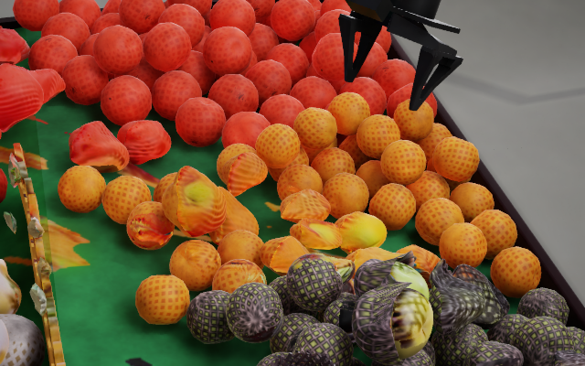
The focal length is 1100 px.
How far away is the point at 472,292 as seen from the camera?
1.335m

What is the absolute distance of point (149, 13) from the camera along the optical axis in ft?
6.310

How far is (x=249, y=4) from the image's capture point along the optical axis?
1.958m

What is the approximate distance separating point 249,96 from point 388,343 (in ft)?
2.393

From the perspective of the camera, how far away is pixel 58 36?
1890mm

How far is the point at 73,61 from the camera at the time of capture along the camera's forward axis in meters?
1.830

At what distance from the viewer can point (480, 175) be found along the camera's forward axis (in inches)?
67.46

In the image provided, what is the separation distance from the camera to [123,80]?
178.4 cm

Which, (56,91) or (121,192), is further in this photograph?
(56,91)

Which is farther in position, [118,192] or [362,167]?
[362,167]

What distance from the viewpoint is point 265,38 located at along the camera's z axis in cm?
199.2

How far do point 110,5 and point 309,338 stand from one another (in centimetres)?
100.7

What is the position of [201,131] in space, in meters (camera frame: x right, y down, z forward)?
(-0.144, -0.082, 1.747)

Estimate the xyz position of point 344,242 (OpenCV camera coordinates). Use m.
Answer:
(0.072, 0.084, 1.544)

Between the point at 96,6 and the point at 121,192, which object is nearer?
the point at 121,192

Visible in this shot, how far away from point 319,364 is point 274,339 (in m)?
0.182

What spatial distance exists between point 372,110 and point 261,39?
27.0 cm
